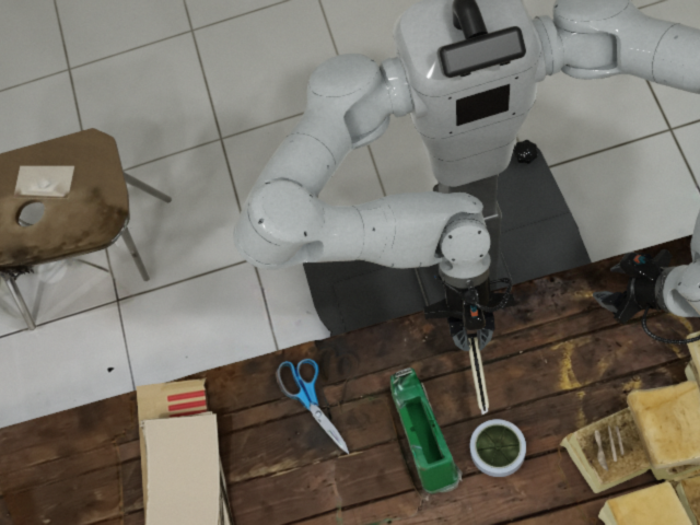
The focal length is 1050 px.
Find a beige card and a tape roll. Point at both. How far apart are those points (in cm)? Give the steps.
Beige card: at (174, 493), depth: about 185.3 cm
Tape roll: at (490, 444), depth: about 184.7 cm
Gap in the image plane: about 56.6 cm
Depth gap = 185.3 - 184.7 = 0.6 cm
Distance = sqrt(gap in the image plane^2 + depth gap^2) = sqrt(56.6^2 + 0.6^2) = 56.6 cm
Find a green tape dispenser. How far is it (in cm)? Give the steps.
Location: (408, 406)
Edge pixels: (395, 373), (447, 492)
Apparent size = sqrt((447 - 395)^2 + (492 - 373)^2) = 130 px
True size: about 23.0 cm
Distance = focal length * true size / apparent size = 1050 * 23.0 / 130 = 185.8 cm
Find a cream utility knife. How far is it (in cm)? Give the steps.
Location: (481, 382)
Edge pixels: (471, 333), (485, 413)
Apparent size = sqrt((485 - 471)^2 + (413 - 333)^2) = 81 px
True size: about 14.0 cm
Distance = focal length * true size / apparent size = 1050 * 14.0 / 81 = 181.5 cm
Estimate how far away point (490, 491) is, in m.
1.838
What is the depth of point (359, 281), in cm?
276.4
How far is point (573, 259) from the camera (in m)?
2.707
